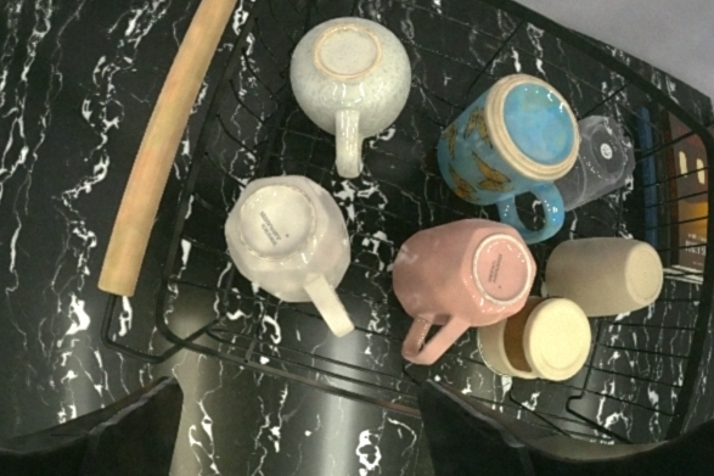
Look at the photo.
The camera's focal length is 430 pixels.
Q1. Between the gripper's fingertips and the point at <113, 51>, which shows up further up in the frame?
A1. The point at <113, 51>.

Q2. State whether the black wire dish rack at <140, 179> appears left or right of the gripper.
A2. Left.

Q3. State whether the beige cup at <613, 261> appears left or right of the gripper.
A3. Right.

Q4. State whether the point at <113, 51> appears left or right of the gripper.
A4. Left.

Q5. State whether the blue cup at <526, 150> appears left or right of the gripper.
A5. Right.

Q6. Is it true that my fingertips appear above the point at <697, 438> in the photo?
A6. Yes.

